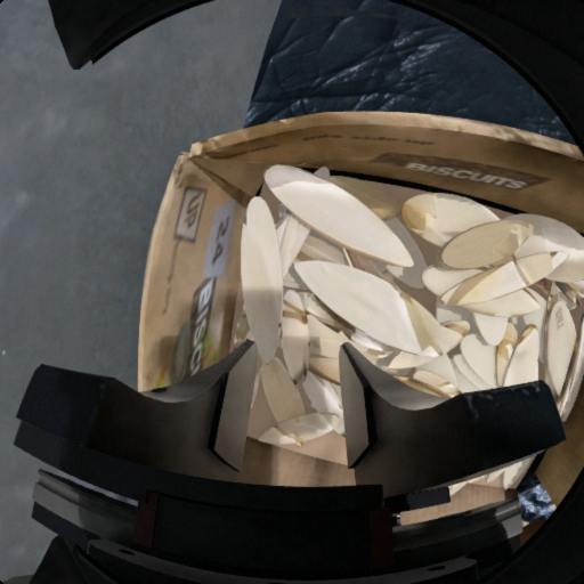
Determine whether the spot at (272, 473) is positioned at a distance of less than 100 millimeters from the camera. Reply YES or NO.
NO
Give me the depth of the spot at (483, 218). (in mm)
143 millimeters
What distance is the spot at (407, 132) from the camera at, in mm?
104 millimeters
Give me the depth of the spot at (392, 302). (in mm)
167 millimeters
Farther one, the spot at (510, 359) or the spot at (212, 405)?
the spot at (510, 359)
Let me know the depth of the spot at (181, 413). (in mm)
61 millimeters
